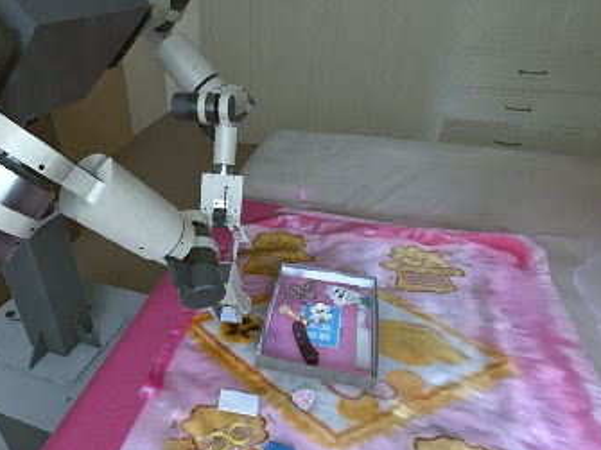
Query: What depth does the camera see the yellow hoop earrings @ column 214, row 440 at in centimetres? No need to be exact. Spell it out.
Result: seventy-one centimetres
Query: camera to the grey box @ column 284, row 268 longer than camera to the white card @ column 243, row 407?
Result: yep
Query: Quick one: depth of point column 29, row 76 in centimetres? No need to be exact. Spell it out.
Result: sixty-three centimetres
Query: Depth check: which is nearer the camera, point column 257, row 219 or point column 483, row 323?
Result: point column 483, row 323
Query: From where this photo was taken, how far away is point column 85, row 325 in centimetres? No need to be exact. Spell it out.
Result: one hundred thirteen centimetres
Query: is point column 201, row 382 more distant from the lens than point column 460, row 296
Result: nope
